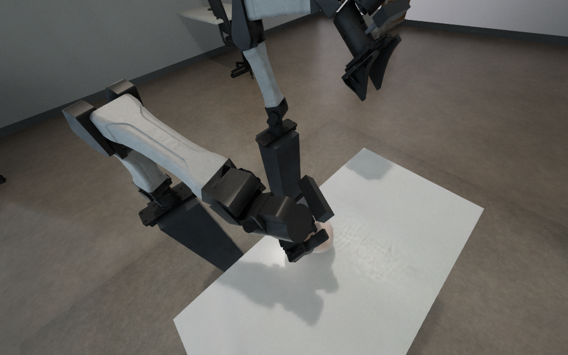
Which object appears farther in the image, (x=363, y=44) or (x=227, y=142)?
(x=227, y=142)

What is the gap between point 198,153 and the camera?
0.927ft

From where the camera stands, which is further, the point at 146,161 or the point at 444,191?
the point at 444,191

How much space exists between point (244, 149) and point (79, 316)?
63.00 inches

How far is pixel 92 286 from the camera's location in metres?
1.22

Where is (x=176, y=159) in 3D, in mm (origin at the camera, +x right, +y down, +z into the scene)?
(-155, -26, 269)

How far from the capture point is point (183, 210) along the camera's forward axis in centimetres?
64.2

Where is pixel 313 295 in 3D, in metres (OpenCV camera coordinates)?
(0.072, 0.285, 0.453)

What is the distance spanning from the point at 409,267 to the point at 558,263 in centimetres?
140.2

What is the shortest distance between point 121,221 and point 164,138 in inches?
68.26

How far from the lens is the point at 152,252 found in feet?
4.36

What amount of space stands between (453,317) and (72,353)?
80.04 inches

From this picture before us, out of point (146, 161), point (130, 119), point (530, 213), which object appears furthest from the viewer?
point (530, 213)

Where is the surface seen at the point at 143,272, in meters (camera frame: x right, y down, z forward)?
(-0.934, 0.631, 1.248)

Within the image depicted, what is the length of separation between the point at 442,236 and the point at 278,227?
19.99 inches

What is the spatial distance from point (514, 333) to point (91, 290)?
7.795 ft

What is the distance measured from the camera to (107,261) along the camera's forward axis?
4.317ft

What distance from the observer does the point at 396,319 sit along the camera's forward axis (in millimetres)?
411

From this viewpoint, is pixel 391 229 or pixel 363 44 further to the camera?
pixel 391 229

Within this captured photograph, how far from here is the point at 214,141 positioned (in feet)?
6.71

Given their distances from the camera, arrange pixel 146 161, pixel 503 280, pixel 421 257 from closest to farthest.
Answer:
1. pixel 146 161
2. pixel 421 257
3. pixel 503 280

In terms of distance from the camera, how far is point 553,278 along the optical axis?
102.3 centimetres

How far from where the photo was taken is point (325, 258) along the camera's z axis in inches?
19.77
